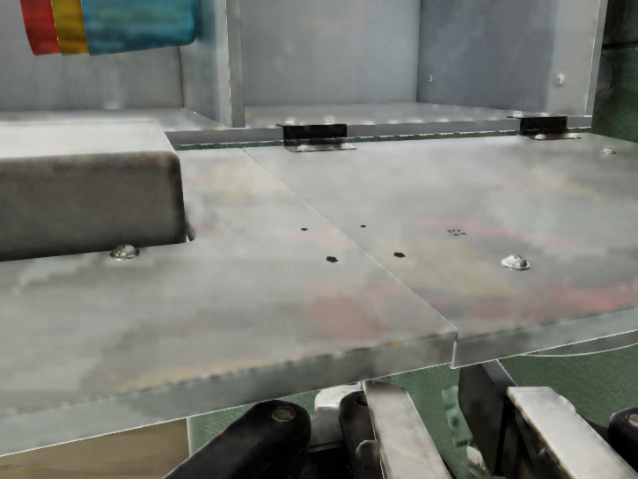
Between the yellow cup near (71, 9) and the surface at (134, 375), which is nearer the lens? surface at (134, 375)
Between the surface at (79, 283) and the red cup near (42, 11), which is nearer the lens? surface at (79, 283)
Between the surface at (259, 469) and the surface at (77, 29), which is nearer the lens? surface at (259, 469)
Between the surface at (218, 111) and the surface at (533, 212), which is nearer the lens? surface at (533, 212)
How much is the distance from the yellow cup near (71, 9) to the red cup near (42, 11), in millimeters? 19
What's the camera's distance to the surface at (293, 224), in millimeters? 208
